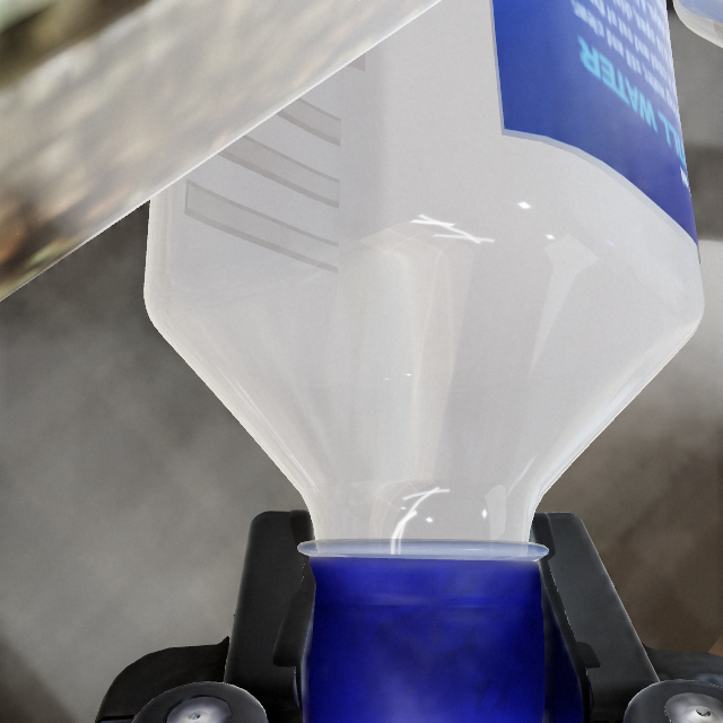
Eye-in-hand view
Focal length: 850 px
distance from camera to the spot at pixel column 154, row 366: 15.4 centimeters
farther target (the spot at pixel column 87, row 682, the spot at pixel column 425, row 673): The spot at pixel column 87, row 682
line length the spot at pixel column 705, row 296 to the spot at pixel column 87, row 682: 14.7 centimeters
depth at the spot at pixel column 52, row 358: 15.0 centimeters
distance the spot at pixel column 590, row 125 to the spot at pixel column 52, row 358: 10.3 centimeters
